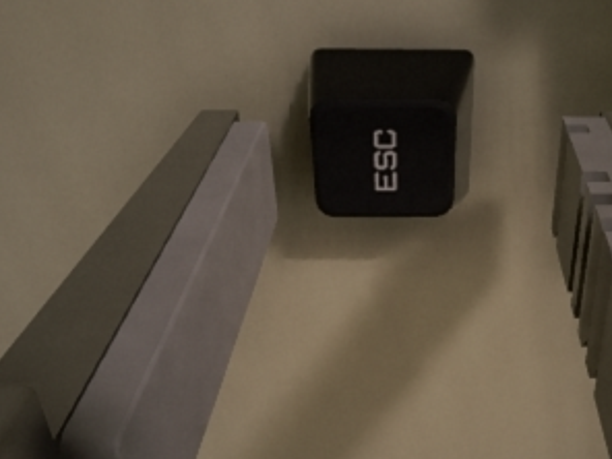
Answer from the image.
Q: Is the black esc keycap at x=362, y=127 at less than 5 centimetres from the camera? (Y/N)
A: N.
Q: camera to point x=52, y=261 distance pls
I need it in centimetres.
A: 10.9
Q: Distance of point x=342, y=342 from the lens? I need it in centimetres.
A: 11.0
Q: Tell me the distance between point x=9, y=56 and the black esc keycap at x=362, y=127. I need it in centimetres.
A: 4.1
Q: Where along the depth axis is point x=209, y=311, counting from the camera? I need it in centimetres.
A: 5.8
